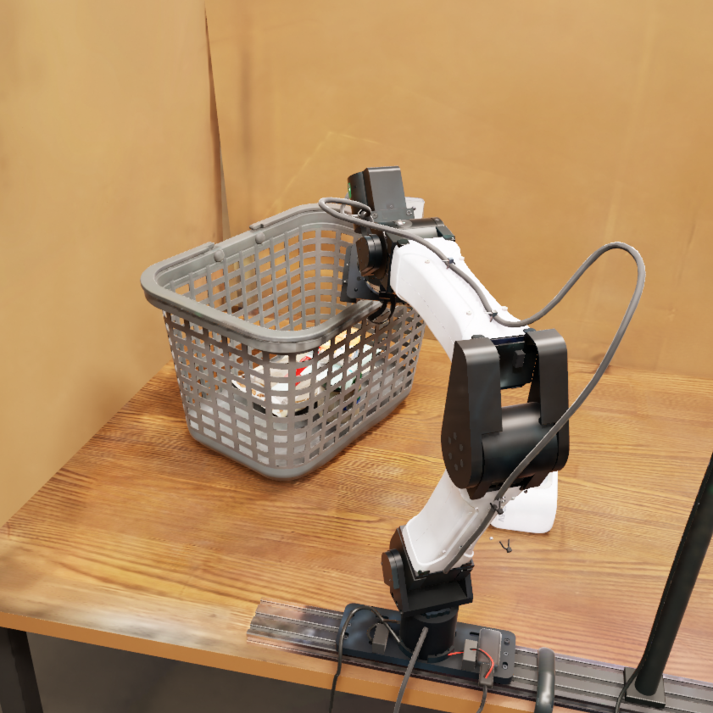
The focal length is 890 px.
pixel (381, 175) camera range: 3.1 ft
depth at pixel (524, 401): 5.0 ft
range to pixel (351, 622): 3.3 ft
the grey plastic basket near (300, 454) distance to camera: 4.1 ft
